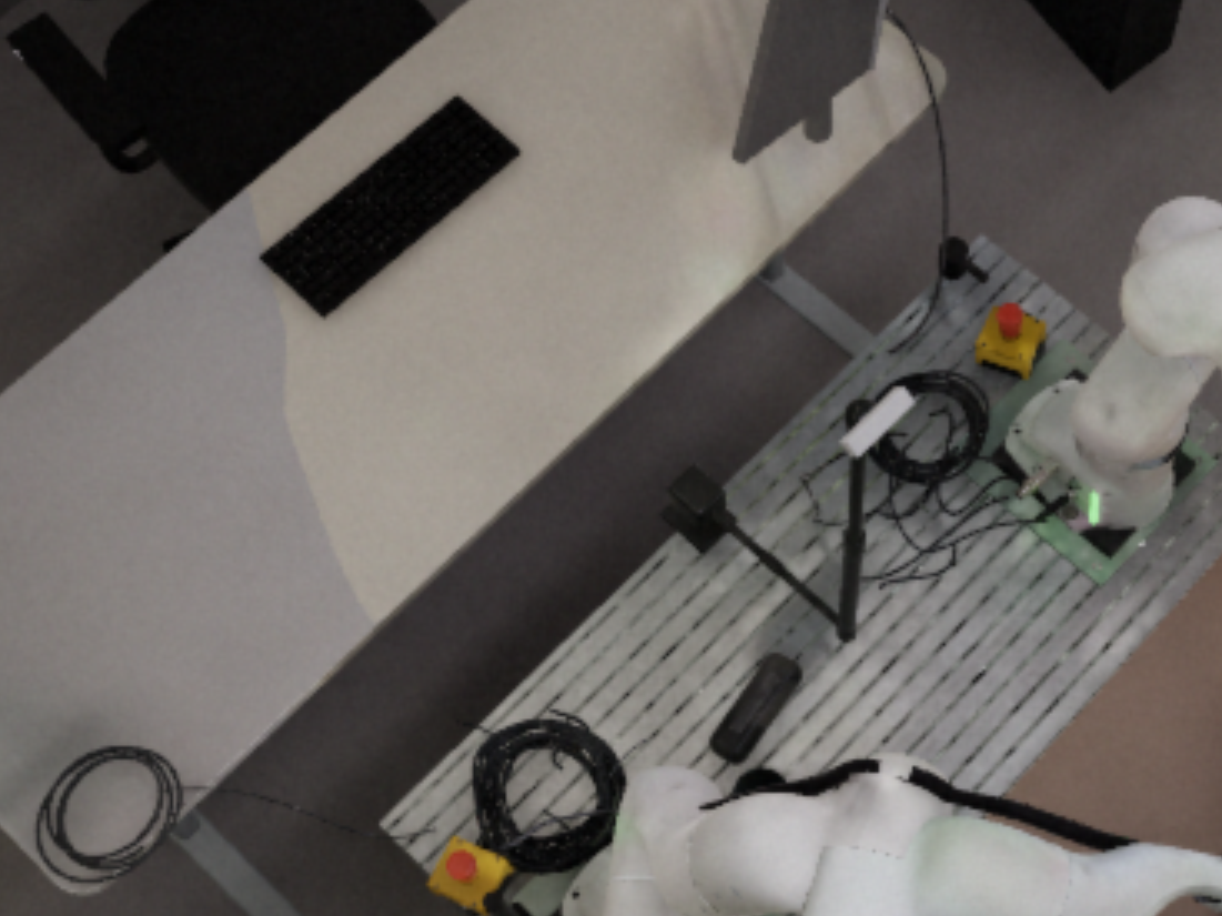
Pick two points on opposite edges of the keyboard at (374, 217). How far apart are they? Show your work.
Actual size ≈ 35.8 cm
Endpoints: (290, 288), (489, 123)
Apparent size = √((489 - 290)² + (288 - 123)²) = 259 px
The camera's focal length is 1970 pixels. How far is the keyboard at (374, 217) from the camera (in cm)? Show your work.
Distance from the camera = focal length · actual size / apparent size = 1970 · 35.8 / 259 = 272.3 cm
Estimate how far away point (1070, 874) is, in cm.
170.4
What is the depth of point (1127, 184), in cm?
359.5
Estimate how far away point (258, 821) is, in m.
3.161
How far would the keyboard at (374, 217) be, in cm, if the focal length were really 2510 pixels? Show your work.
Distance from the camera = focal length · actual size / apparent size = 2510 · 35.8 / 259 = 346.9 cm
